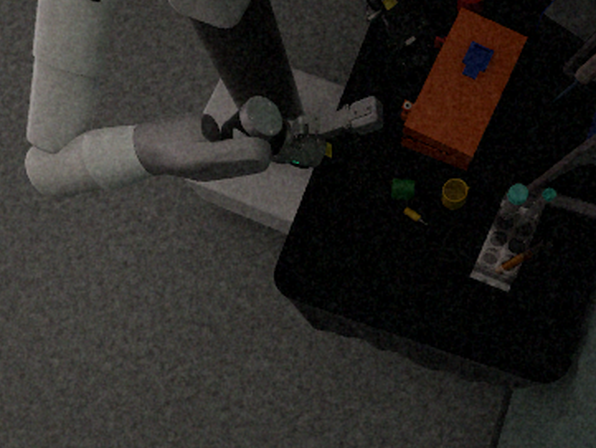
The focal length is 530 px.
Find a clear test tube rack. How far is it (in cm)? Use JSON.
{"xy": [506, 242], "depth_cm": 97.0}
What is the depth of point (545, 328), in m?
1.006
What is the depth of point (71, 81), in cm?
74.8
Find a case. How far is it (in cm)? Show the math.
Pixel: (468, 111)
Endpoints: (422, 153), (484, 18)
Size in pixels = √((484 - 422)² + (153 - 18)²) = 149 px
Real size ≈ 28.9 cm
Distance = focal length × real size / size in pixels = 530 × 28.9 / 149 = 102.8 cm
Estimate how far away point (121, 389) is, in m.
1.826
